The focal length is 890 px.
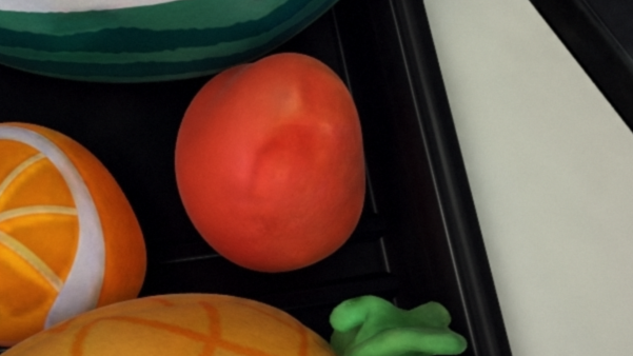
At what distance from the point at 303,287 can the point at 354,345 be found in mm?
59

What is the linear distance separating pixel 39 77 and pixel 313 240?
0.322 feet

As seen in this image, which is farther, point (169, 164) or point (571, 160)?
point (571, 160)

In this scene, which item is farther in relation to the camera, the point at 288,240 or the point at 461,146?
the point at 461,146

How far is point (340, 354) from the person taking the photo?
8.52 inches

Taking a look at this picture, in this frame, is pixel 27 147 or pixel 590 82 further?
pixel 590 82

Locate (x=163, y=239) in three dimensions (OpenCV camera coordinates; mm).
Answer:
(-42, 17, 245)

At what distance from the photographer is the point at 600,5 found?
34.5 cm

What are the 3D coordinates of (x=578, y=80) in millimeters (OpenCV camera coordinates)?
(82, -31, 284)

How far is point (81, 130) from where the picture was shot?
25.2cm

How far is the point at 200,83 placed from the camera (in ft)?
0.859

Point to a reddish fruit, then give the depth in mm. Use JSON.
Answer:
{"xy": [291, 163], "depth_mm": 205}

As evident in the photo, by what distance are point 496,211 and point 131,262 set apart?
113 millimetres

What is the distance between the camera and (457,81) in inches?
10.92

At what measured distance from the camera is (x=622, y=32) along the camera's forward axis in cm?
34.3

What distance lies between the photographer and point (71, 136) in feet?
0.822

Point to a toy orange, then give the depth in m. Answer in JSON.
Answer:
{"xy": [10, 206], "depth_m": 0.192}

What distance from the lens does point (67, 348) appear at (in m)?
0.162

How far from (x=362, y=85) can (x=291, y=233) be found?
2.70 inches
